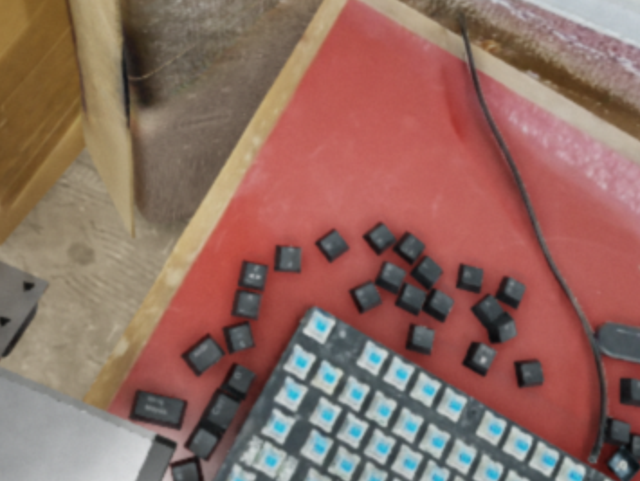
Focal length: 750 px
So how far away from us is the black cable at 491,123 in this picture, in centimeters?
52.6 centimetres
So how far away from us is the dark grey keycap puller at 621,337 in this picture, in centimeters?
52.9 centimetres
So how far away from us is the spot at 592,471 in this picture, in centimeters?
48.5 centimetres
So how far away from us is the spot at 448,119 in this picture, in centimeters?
55.0 centimetres
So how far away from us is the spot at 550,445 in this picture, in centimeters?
48.3 centimetres
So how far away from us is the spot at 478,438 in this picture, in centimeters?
47.7 centimetres
